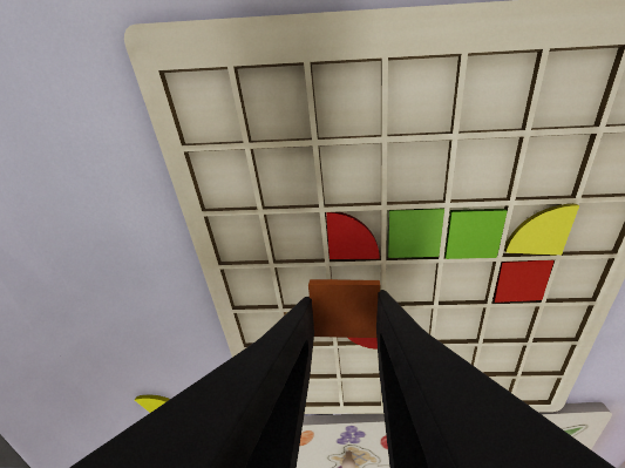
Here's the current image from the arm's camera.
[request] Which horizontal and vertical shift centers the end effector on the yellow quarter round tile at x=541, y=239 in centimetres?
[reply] Move the gripper 9.0cm right and 1.1cm up.
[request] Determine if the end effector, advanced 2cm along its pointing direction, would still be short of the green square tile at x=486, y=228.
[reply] Yes
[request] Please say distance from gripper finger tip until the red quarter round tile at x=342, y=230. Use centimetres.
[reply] Around 3.9cm, I'd say.
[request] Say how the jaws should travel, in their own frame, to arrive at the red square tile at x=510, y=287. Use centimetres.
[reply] It's 8.4cm right, 1.8cm down and 3.4cm forward in the gripper's frame.
